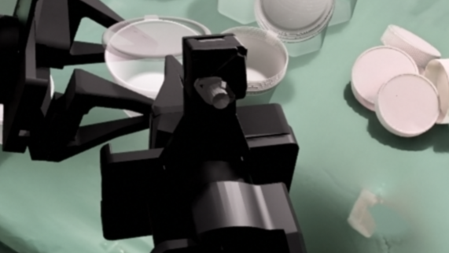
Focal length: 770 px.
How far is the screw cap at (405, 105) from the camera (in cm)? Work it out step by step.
Real size ≈ 5.8 cm
Opposite edges: (384, 127), (430, 82)
Size in pixels = sqrt((430 - 384)^2 + (127 - 82)^2) = 64 px
Depth = focal length * real size / size in pixels = 770 * 5.8 / 64 = 69.8 cm
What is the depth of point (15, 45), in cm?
47.4
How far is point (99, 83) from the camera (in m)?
0.471
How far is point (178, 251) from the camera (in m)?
0.351
